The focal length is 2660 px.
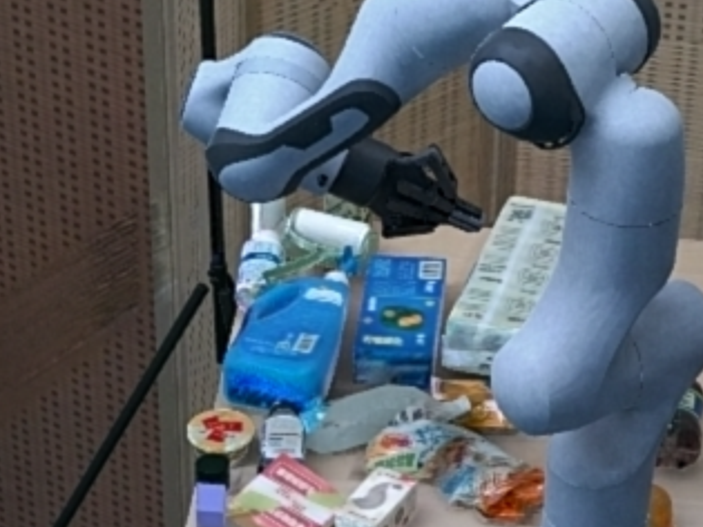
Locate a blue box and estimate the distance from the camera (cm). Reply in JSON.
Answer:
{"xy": [409, 324], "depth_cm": 317.7}

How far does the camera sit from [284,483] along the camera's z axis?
2919 millimetres

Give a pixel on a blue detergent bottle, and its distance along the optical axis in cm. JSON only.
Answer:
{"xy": [280, 336], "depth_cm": 312.0}

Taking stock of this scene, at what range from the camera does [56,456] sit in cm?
385.6

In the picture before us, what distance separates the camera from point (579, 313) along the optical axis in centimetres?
253.3

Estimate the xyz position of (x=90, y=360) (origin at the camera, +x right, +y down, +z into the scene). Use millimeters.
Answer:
(-362, 135, 3710)

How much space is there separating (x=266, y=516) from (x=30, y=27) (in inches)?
34.85

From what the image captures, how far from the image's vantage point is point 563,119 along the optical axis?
7.930 ft

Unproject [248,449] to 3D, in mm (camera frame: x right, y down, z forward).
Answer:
(-118, 214, 3056)

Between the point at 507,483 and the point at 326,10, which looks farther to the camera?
the point at 326,10

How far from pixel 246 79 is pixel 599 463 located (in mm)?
531

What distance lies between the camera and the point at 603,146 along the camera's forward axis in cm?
244.3

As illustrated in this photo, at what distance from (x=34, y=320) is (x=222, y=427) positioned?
77.0 cm

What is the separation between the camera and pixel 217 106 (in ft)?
9.163

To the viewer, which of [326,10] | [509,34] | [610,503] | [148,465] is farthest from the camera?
[326,10]

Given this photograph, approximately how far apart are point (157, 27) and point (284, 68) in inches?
24.92

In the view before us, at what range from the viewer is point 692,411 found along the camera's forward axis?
9.932ft

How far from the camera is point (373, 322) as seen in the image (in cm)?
318.1

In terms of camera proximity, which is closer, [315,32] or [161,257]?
[161,257]
